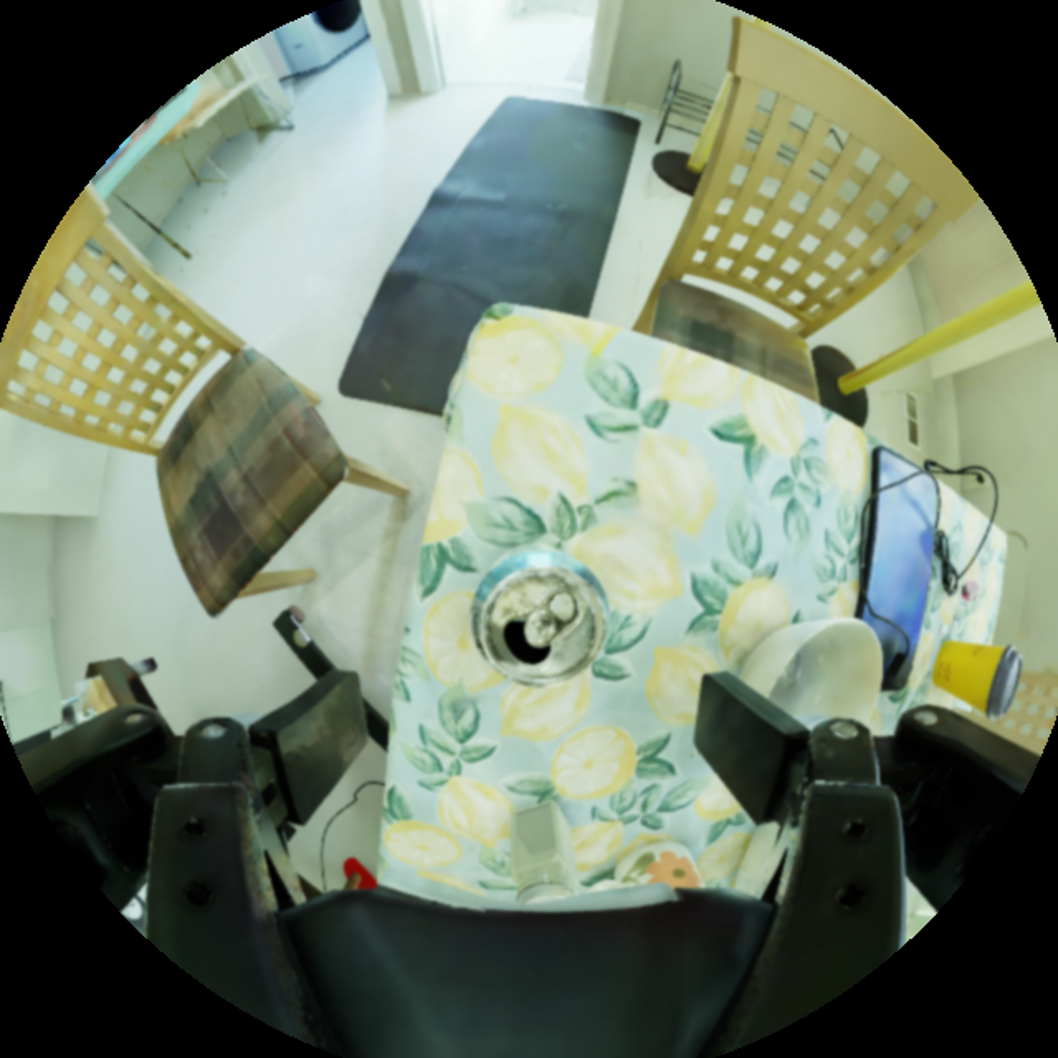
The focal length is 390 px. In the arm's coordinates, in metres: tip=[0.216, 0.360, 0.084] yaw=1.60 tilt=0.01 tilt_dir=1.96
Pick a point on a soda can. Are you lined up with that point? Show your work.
Soda can: at (549, 625)
Where the gripper would land: (527, 636)
Offset right in the picture ≈ 0.010 m
Offset up in the picture ≈ 0.005 m
Picture right, in the arm's axes = (cos(yaw), sin(yaw)) = (cos(1.60), sin(1.60)) = (-0.029, 1.000)
Picture up, in the arm's axes = (-sin(yaw), cos(yaw)) = (-1.000, -0.029)
Move = offset right · picture right + offset up · picture up = 0.010 · (-0.029, 1.000) + 0.005 · (-1.000, -0.029) = (-0.005, 0.010) m
Goal = tip + move = (0.216, 0.360) + (-0.005, 0.010) = (0.211, 0.370) m
Length of the move = √((-0.005)² + 0.010²) = 0.011 m
Lined up (within 0.02 m)? 0.011 < 0.02, so yes
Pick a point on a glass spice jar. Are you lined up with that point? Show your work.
Glass spice jar: at (529, 848)
Where the gripper would land: (527, 636)
Offset right in the picture ≈ 0.002 m
Offset up in the picture ≈ -0.194 m
Picture right, in the arm's axes = (cos(yaw), sin(yaw)) = (cos(1.60), sin(1.60)) = (-0.029, 1.000)
Picture up, in the arm's axes = (-sin(yaw), cos(yaw)) = (-1.000, -0.029)
Move = offset right · picture right + offset up · picture up = 0.002 · (-0.029, 1.000) + (-0.194) · (-1.000, -0.029) = (0.194, 0.008) m
Goal = tip + move = (0.216, 0.360) + (0.194, 0.008) = (0.410, 0.368) m
Length of the move = √(0.194² + 0.008²) = 0.194 m
Lined up (within 0.02 m)? 0.194 ≥ 0.02, so no
